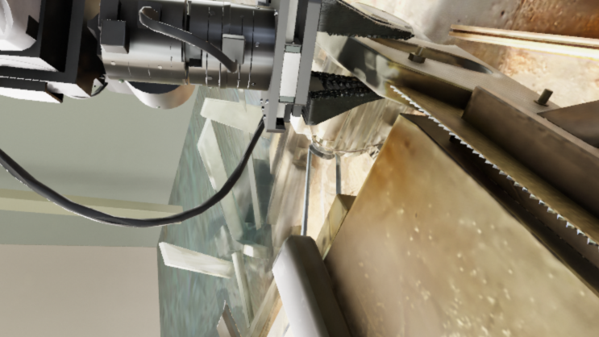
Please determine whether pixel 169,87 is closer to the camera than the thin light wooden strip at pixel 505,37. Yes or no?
yes
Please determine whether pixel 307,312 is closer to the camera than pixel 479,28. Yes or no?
yes
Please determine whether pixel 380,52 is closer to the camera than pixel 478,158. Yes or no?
no
